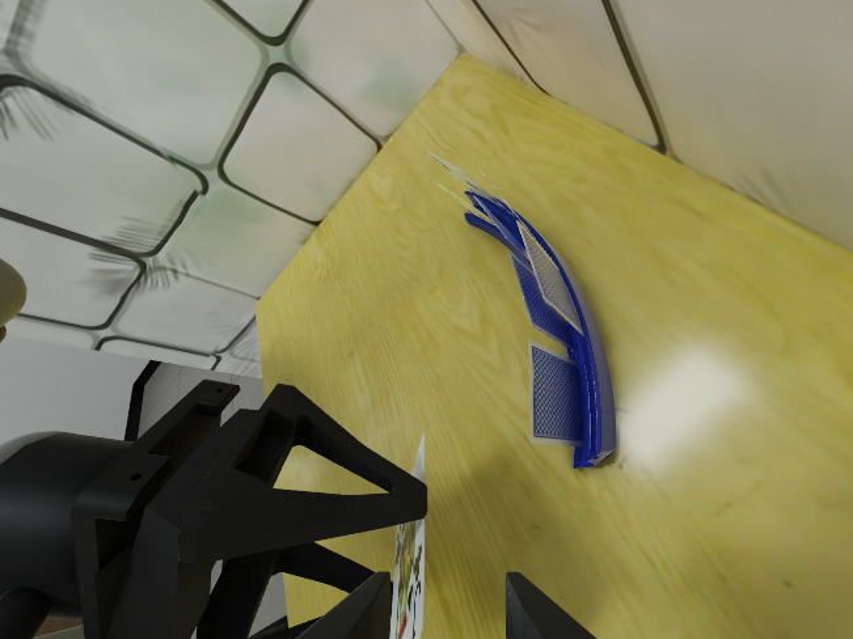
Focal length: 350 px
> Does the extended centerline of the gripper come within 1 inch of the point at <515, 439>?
nope
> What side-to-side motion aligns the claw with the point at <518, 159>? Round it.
3 inches to the right
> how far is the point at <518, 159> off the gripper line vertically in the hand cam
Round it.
10 inches up
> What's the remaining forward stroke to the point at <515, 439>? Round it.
roughly 9 inches
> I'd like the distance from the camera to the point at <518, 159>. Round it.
roughly 16 inches
